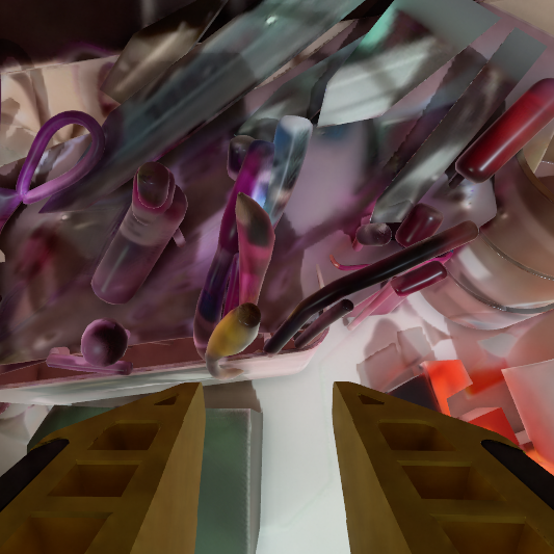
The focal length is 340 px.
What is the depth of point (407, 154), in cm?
17.0
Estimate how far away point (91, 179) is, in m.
0.168
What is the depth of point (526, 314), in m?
0.207
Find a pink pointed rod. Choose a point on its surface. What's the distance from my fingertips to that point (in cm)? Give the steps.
Where the fingertips would meet: pixel (267, 393), depth ≈ 9.0 cm
Pink pointed rod: pixel (251, 212), depth ≈ 9.1 cm
Forward = object depth − fingertip depth = 9.1 − 9.0 = 0.1 cm
Right of the fingertips ≈ -0.4 cm
Down from the fingertips ≈ -4.8 cm
Straight-line distance = √(forward² + right² + down²) = √(0.1² + (-0.4)² + (-4.8)²) = 4.8 cm
